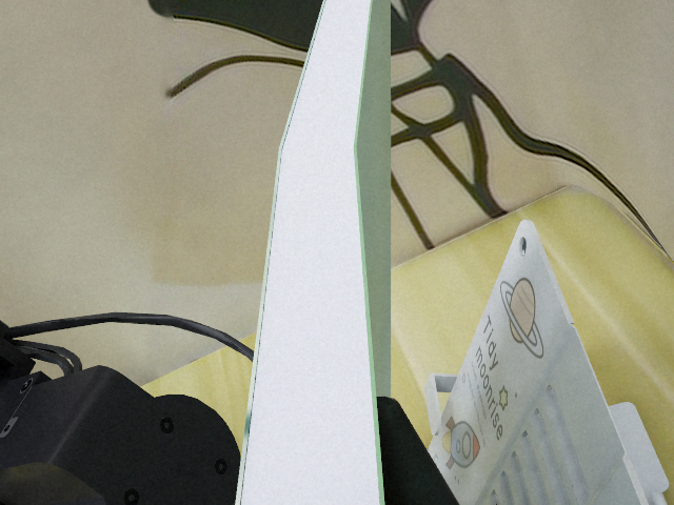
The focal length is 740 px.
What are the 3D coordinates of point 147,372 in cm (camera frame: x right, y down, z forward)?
(-16.2, 10.3, 63.5)

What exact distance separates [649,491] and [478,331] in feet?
0.419

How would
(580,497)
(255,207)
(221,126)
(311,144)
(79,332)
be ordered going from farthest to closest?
(79,332) → (255,207) → (221,126) → (580,497) → (311,144)

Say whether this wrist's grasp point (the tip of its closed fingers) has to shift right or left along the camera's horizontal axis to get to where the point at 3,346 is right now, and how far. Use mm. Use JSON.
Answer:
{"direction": "left", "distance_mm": 133}

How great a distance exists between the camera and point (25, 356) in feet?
0.991

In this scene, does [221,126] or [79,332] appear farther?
[79,332]

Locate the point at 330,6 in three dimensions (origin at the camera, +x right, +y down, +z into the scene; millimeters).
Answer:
(-1, -37, 112)

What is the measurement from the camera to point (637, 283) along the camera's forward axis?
0.505 meters

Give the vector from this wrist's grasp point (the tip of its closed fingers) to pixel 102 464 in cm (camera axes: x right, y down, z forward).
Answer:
(-7.2, 3.9, 12.6)

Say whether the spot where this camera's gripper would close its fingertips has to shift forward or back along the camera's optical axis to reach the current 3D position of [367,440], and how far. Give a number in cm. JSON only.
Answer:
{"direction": "back", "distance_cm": 4.9}

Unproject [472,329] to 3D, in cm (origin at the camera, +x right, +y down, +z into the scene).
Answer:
(9.7, 5.5, 53.0)

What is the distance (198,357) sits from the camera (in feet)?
2.086

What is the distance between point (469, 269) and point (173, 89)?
0.843 feet

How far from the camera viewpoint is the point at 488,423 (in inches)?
14.43

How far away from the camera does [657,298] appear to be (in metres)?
0.491

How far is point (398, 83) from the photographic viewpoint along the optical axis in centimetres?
50.4

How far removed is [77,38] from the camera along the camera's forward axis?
45.7 cm

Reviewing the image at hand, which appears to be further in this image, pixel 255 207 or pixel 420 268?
pixel 420 268

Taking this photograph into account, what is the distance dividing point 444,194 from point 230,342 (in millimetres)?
297

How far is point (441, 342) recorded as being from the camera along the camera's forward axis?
532 mm

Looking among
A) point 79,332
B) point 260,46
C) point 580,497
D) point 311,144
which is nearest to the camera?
point 311,144

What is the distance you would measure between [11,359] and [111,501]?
0.328ft

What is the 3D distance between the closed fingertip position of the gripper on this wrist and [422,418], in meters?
0.403

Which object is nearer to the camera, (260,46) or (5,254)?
(260,46)

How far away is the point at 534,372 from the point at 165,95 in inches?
11.97

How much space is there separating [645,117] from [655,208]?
7.5cm

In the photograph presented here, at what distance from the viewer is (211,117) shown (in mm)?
504
